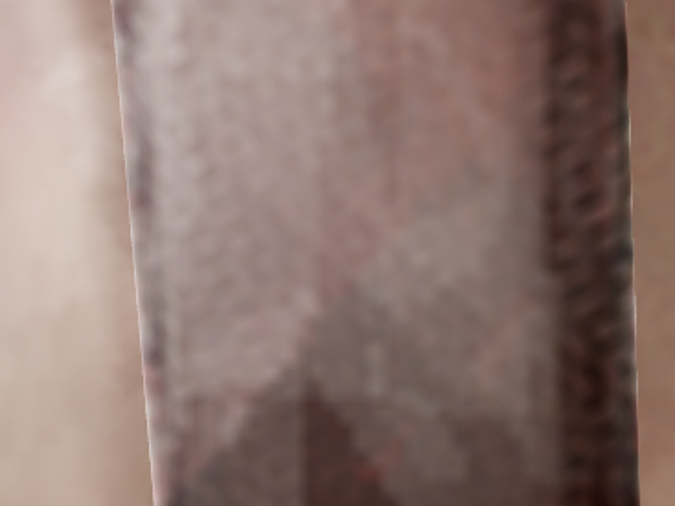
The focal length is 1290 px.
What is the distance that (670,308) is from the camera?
239 mm

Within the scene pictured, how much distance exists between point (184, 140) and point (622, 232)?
0.158 feet

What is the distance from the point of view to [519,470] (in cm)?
13.9

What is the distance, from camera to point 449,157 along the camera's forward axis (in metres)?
0.137

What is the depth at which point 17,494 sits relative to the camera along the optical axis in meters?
0.247

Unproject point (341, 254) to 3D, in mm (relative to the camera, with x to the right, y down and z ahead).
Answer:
(0, 0, 140)

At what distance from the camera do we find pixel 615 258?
135 mm

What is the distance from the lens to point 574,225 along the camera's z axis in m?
0.135

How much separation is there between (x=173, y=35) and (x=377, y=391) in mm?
44

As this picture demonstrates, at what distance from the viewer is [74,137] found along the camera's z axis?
0.230m

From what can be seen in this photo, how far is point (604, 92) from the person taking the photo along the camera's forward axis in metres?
0.133

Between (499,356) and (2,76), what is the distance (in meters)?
0.123

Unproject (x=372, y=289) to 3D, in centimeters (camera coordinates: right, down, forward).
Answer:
(0.4, 0.4, 14.0)

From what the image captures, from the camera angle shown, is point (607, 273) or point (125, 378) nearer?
point (607, 273)

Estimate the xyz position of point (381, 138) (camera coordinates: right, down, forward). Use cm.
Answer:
(0.5, -1.2, 13.8)

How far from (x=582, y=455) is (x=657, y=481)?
11.8cm

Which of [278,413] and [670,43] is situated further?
[670,43]

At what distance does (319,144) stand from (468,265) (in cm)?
2.1

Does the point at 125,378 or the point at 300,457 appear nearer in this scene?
the point at 300,457

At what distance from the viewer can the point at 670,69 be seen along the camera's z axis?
22.8 cm

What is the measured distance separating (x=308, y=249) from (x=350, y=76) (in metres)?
0.019
